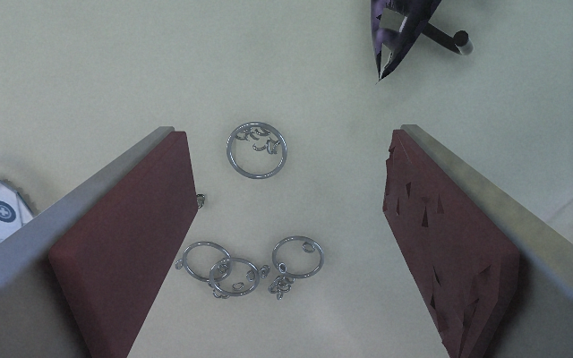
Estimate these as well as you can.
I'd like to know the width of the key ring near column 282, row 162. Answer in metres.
0.026 metres
